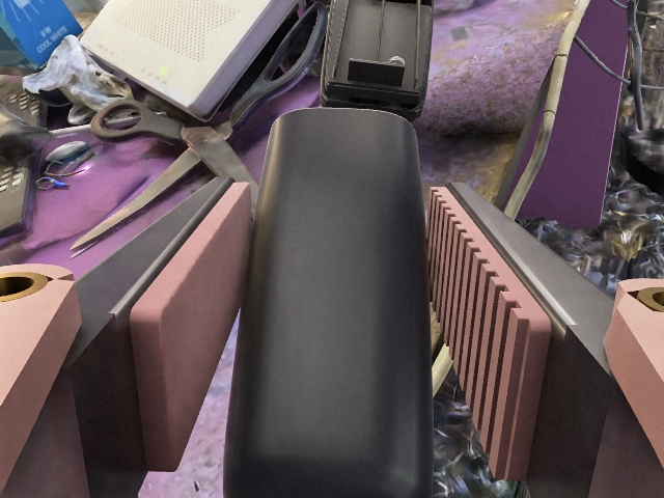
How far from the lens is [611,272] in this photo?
1357 millimetres

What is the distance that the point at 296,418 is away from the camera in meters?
0.076

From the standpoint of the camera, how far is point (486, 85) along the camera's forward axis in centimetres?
35.1

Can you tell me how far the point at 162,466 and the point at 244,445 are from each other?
0.019 metres

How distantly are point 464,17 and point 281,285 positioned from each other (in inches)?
14.92

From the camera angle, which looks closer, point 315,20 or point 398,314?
point 398,314

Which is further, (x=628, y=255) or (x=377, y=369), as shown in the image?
(x=628, y=255)

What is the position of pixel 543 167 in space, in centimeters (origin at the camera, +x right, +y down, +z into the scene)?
(52.9, -20.4, 138.1)

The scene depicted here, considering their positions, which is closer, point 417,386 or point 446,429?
point 417,386

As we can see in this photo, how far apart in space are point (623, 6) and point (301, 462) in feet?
2.390

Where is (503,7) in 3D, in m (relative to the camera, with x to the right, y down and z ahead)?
(0.125, -0.176, 0.402)

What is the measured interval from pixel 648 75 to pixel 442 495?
4.145ft

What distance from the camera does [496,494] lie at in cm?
115.8

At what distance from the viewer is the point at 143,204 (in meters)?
0.361

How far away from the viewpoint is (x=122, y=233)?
35.3cm

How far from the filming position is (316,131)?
0.120 m

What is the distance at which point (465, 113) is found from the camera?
0.339 m
